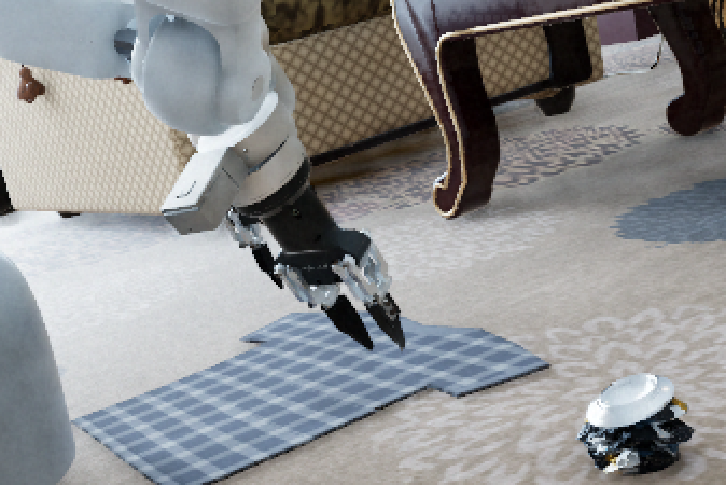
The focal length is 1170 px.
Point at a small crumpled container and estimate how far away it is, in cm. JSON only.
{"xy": [640, 412], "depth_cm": 81.6}
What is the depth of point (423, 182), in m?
2.213
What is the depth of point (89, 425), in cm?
125.4
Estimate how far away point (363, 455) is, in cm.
99.6
